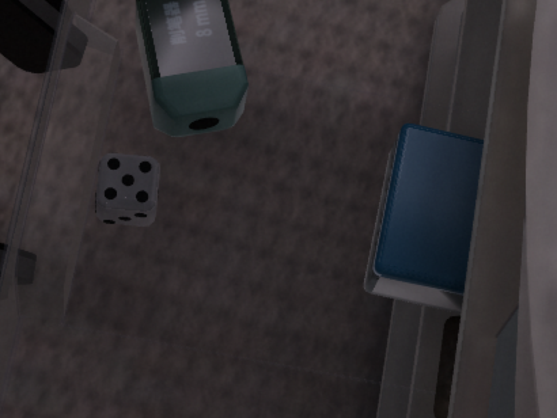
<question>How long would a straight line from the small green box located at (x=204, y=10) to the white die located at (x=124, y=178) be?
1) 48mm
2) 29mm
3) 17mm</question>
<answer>1</answer>
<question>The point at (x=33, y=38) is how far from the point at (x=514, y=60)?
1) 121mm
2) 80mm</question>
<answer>1</answer>
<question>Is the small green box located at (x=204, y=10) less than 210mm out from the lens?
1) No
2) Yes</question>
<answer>1</answer>
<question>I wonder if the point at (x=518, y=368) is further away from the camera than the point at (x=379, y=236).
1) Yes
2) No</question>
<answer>2</answer>
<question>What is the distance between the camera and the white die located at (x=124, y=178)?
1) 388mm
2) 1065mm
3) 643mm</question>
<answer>1</answer>
